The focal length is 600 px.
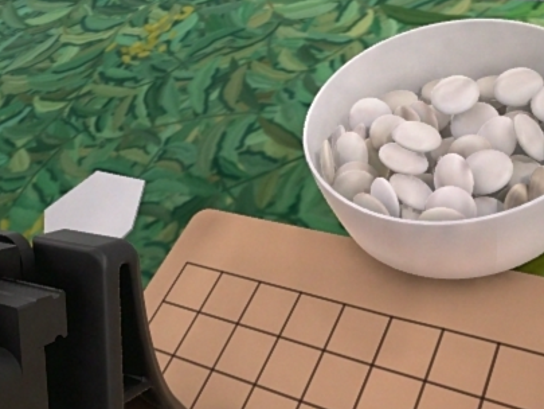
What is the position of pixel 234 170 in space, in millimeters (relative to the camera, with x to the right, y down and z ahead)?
(-21, -20, 349)

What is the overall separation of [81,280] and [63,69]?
40.5 centimetres

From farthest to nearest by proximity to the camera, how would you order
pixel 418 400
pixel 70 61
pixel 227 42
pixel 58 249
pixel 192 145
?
pixel 70 61 > pixel 227 42 > pixel 192 145 > pixel 418 400 > pixel 58 249

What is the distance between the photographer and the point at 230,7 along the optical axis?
0.472 meters

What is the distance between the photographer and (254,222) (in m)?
0.314

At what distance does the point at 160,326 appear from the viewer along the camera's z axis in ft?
0.951

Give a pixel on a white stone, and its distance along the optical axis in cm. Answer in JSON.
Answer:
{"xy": [456, 98], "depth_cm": 26.6}

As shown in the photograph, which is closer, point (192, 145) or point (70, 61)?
point (192, 145)

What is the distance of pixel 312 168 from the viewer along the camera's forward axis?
0.837 ft

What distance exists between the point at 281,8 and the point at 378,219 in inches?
10.54

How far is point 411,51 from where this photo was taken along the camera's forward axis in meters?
0.306

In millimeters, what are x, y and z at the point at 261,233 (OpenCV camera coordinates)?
(-5, 15, 308)

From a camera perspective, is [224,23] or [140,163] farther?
[224,23]

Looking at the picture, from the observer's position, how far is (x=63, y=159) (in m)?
0.410

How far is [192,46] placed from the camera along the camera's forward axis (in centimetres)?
45.2

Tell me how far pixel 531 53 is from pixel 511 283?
114 millimetres

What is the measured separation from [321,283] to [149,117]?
0.195 meters

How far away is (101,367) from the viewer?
12.2 cm
